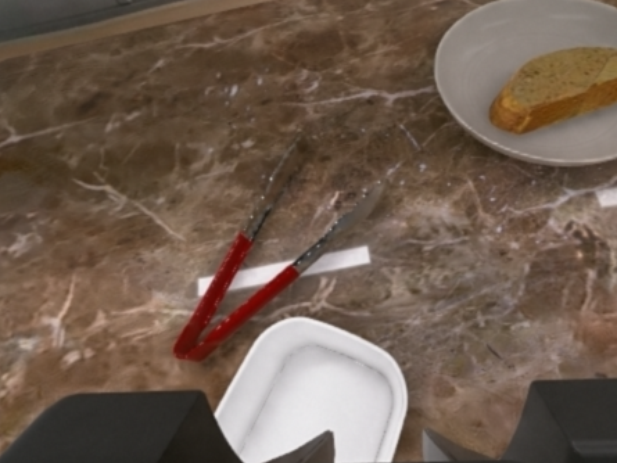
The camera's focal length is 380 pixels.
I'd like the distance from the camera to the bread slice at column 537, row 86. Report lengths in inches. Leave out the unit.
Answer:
13.9
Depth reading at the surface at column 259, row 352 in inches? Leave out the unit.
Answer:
11.6
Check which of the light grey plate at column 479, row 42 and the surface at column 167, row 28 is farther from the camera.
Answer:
surface at column 167, row 28
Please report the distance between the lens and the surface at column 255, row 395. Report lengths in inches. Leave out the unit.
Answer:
12.2
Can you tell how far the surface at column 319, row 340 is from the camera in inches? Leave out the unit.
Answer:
12.5
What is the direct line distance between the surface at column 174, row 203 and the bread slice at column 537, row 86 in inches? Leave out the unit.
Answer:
15.8
